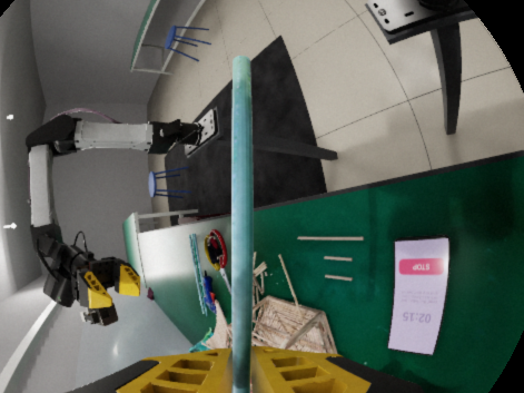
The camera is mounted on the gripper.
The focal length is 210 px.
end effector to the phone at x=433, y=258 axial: 9.0 cm.
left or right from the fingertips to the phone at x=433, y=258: Right.
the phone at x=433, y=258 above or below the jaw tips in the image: Above.
